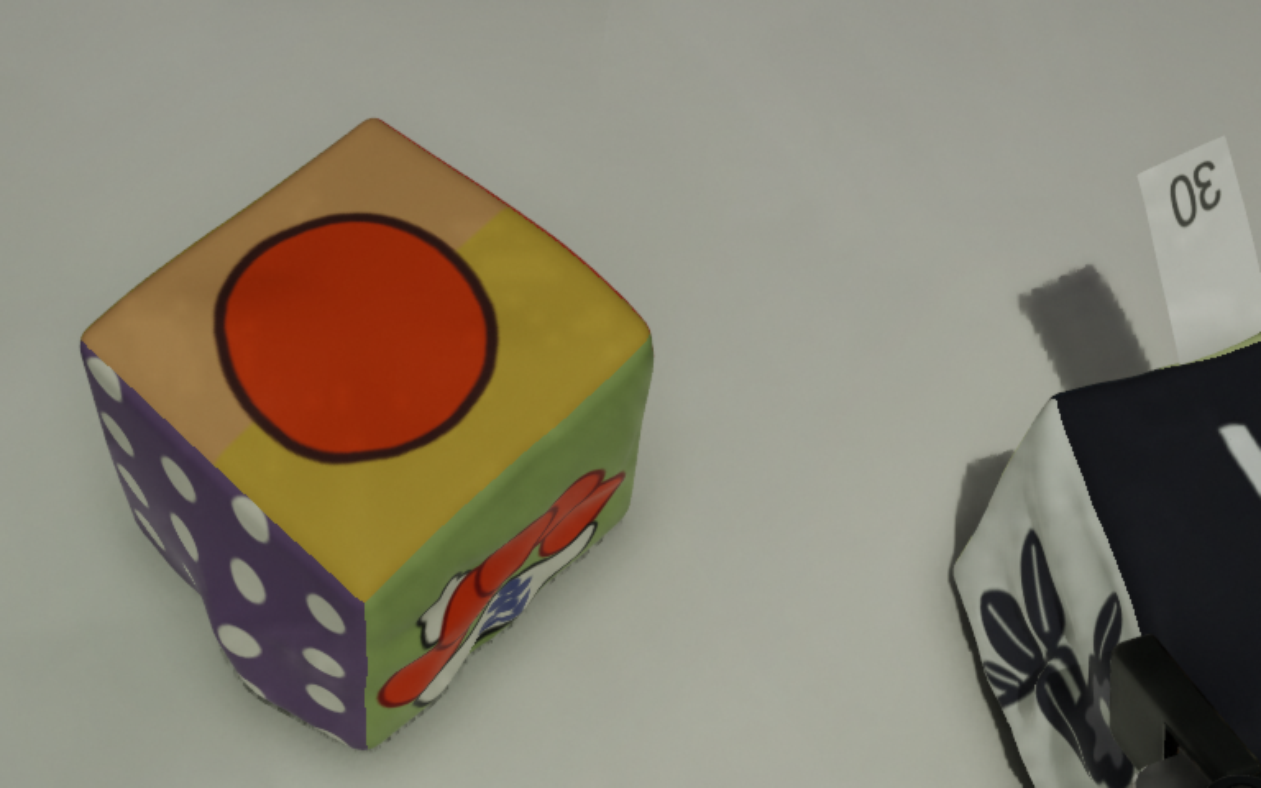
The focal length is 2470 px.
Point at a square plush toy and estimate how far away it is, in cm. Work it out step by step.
Position in the image: (301, 478)
Endpoints: (187, 584), (549, 235)
Apparent size = √((549 - 187)² + (584 - 235)²) = 503 px
Physical size ≈ 9.4 cm
Distance from the camera = focal length × physical size / apparent size = 2470 × 9.4 / 503 = 46.2 cm
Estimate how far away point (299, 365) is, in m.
0.432
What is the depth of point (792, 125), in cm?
56.0
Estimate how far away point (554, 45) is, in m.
0.566
